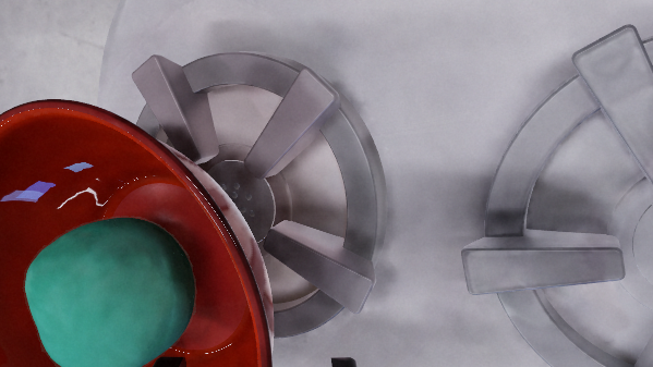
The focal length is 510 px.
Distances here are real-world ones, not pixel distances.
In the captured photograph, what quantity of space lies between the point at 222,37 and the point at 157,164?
6.4 centimetres

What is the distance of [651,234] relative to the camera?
16.6 centimetres

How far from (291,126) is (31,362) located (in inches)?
6.46

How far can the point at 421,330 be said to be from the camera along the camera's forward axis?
21.8cm

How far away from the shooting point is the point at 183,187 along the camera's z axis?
217 mm

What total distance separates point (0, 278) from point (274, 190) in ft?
0.433

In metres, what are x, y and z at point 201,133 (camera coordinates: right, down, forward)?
(-0.054, -0.022, 0.218)

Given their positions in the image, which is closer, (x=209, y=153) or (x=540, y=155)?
(x=540, y=155)

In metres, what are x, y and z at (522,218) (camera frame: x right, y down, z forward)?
(0.068, 0.012, 0.181)

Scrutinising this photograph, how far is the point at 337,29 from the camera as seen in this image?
206mm

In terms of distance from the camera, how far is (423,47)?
195mm

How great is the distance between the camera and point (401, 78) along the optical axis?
0.200 m

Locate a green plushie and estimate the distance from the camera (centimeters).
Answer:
(127, 315), 18.0 centimeters

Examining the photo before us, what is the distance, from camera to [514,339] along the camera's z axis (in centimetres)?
20.4

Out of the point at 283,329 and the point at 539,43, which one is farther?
the point at 283,329

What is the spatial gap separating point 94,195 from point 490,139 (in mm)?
173

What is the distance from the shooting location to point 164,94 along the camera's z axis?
0.702ft

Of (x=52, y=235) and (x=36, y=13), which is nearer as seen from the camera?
(x=52, y=235)
